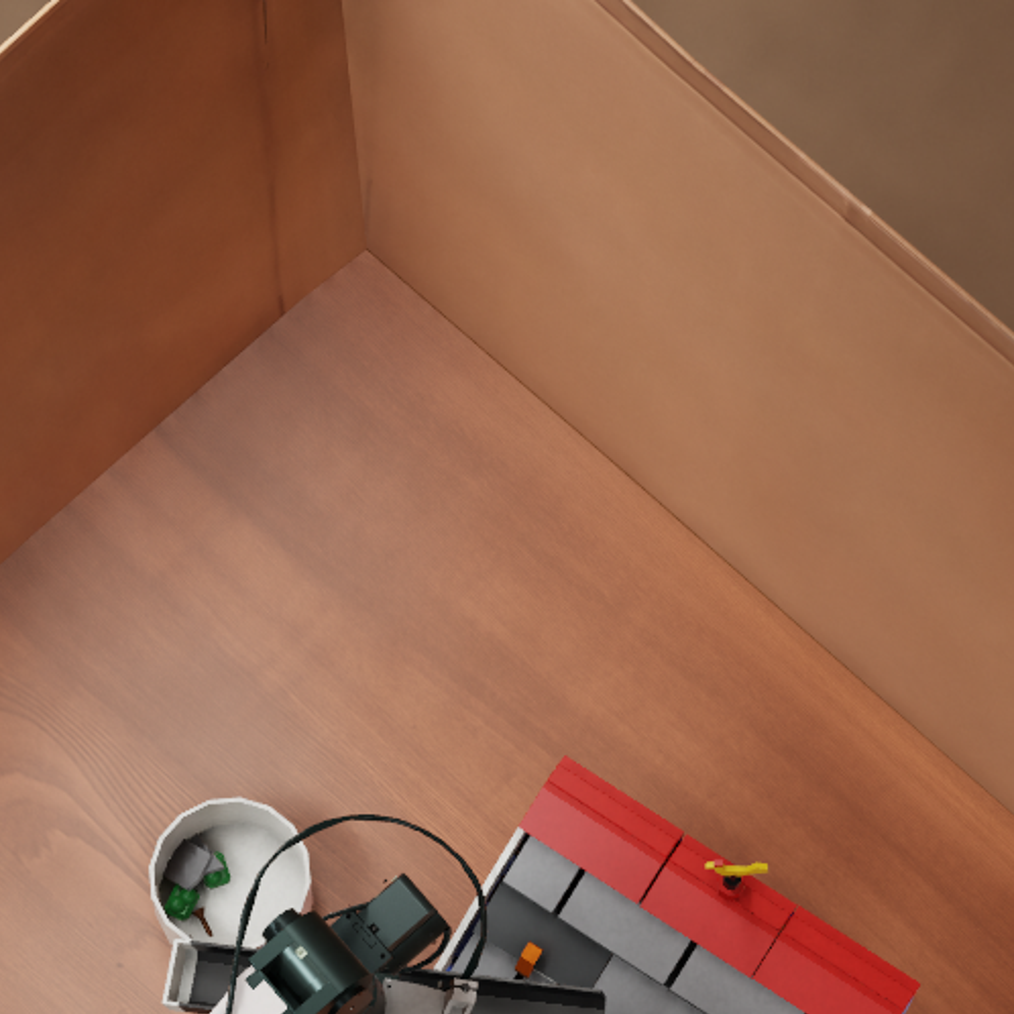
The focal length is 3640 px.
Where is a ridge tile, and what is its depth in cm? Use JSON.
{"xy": [752, 909], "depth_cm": 302.9}
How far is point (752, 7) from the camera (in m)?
4.461
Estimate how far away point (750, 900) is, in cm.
303.1
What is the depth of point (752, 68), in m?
4.433
